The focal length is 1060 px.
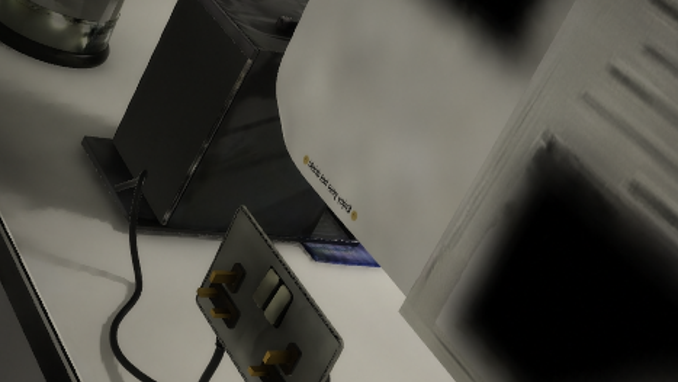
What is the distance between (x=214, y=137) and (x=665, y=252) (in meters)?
0.689

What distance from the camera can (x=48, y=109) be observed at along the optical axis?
1.280 meters

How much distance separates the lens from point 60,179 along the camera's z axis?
1153mm

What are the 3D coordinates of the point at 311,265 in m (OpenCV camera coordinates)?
(-0.032, 0.086, 1.235)

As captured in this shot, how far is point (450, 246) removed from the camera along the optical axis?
22.53 inches

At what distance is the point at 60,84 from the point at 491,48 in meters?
0.904

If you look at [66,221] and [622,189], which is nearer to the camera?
[622,189]

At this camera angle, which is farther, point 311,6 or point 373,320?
point 373,320

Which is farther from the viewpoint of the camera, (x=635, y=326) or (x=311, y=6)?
(x=311, y=6)

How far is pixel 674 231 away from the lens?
46.8cm

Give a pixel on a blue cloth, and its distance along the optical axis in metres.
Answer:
(349, 259), 1.278 metres

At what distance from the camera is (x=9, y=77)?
130.7 cm

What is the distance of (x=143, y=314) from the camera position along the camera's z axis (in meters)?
1.007

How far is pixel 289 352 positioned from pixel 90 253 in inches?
17.68

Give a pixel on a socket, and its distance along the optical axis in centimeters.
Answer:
[301,374], 66.1 centimeters

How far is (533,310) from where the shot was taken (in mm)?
525

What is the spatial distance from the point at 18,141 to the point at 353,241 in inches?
16.16

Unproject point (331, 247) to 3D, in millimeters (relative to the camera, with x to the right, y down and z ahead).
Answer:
(-9, 69, 1284)

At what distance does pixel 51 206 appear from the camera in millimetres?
1099
